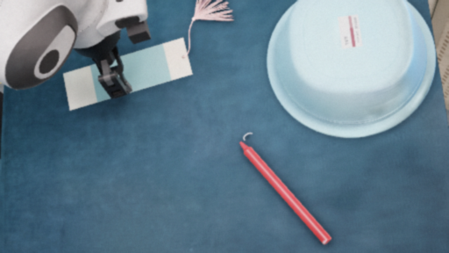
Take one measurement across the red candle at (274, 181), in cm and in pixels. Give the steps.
Actual size ≈ 19.3 cm
Edges: (240, 142), (327, 241)
Size in the image = √((327 − 240)² + (241 − 142)²) = 132 px
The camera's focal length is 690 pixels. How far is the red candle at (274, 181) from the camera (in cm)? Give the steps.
Distance = focal length × actual size ÷ size in the image = 690 × 19.3 ÷ 132 = 100.9 cm
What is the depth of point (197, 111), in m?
1.064
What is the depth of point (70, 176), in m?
1.065
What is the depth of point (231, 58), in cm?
108.0
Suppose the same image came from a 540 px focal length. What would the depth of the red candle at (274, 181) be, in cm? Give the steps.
Distance = focal length × actual size ÷ size in the image = 540 × 19.3 ÷ 132 = 79.0 cm
